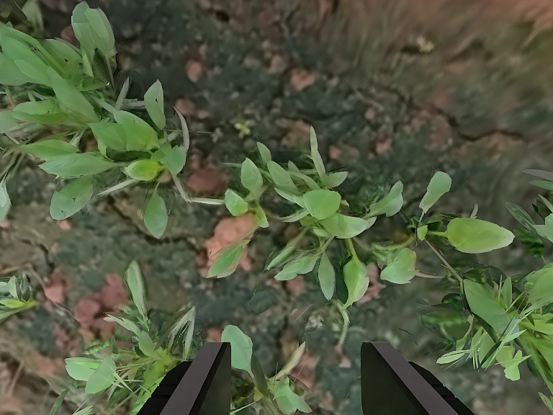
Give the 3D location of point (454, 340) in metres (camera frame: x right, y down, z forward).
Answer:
(0.103, 0.077, 0.162)

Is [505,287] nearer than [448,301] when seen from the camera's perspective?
Yes

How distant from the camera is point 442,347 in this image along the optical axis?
0.171 meters

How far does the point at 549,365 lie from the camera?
15.7 cm

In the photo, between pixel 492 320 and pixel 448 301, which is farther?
pixel 448 301

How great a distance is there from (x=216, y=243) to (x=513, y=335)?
0.521 feet

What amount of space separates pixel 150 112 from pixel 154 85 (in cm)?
1.9

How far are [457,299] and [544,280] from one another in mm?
55

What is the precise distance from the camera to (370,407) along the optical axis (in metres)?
0.073

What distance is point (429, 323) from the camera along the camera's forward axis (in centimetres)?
17.5

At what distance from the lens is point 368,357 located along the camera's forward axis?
0.074m

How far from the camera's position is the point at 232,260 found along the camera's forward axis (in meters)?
0.152

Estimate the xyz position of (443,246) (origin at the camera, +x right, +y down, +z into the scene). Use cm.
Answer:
(11.0, 2.6, 18.4)

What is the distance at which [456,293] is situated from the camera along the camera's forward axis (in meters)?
0.180

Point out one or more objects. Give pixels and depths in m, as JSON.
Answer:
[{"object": "small green weed", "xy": [235, 338], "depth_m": 0.158}, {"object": "pale green seedling", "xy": [159, 117], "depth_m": 0.150}]

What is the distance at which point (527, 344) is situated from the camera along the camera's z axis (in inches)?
6.27

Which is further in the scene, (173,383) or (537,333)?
(537,333)
